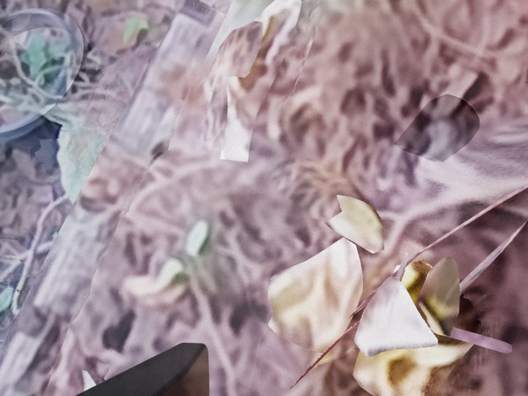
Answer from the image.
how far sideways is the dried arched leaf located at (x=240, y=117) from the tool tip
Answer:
left by 47 mm
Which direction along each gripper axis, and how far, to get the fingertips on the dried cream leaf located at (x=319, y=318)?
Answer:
left by 16 mm, down by 30 mm and forward by 91 mm
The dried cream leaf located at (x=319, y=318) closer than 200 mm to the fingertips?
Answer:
yes
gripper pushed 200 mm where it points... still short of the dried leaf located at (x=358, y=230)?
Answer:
no
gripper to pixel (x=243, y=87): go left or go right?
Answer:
left
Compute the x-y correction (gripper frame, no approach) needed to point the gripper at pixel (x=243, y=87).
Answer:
left by 46 mm and up by 33 mm
